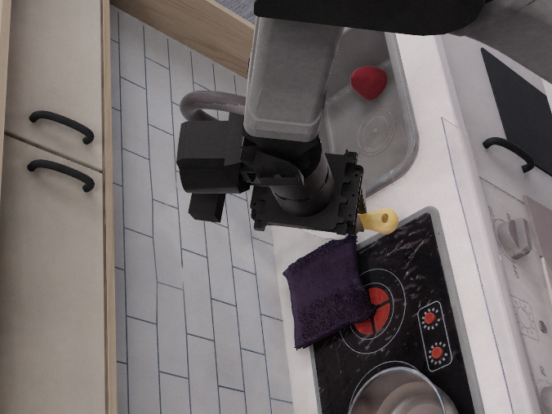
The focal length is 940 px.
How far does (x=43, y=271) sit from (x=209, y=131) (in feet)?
0.584

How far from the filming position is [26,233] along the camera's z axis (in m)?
0.785

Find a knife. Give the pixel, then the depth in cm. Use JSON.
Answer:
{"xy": [385, 224], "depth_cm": 94.1}

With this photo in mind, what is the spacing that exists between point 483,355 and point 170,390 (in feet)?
0.983

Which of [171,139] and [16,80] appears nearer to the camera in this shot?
[16,80]

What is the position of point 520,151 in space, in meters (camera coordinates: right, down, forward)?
(0.277, -0.063, 1.048)

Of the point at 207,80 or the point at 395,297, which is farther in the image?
the point at 207,80

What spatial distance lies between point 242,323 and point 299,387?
93 millimetres

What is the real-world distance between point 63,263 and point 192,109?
0.926 feet

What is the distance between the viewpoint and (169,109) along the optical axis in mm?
1103

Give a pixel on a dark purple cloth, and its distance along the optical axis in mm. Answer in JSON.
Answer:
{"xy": [321, 289], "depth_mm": 1021}

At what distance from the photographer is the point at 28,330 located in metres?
0.743

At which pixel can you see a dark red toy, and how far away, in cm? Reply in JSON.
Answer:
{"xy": [368, 82], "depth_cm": 115.6}

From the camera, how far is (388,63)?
3.873ft

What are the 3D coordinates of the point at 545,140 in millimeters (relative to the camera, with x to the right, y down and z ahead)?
(347, -86, 1187)

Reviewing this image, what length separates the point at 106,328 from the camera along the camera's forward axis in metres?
0.803

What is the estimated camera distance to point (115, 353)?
2.610ft

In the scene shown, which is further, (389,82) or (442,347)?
(389,82)

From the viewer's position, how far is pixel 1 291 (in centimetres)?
74.1

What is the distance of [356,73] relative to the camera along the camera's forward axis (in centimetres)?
115.6
